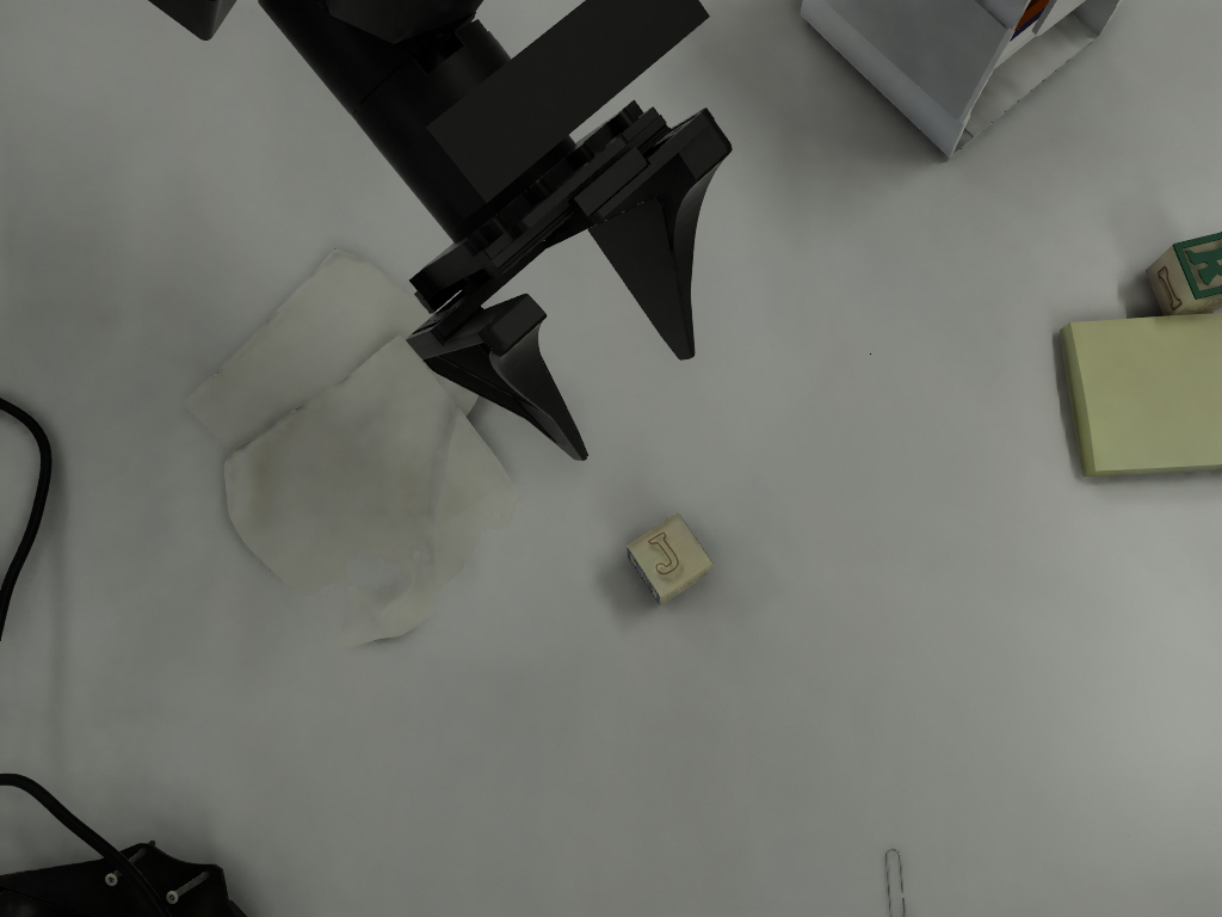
**Question:** How far into the scene is the small letter block at (672, 557), counting from the camera in millimeters? Number only.
**Answer:** 499

**Question:** Quick one: is the small letter block at (672, 557) under 19mm wide? (Y/N)
**Answer:** N

**Question:** what is distance of the black cable at (91, 835) to the camera
Report lengths in millimeters. Number only.
**Answer:** 458

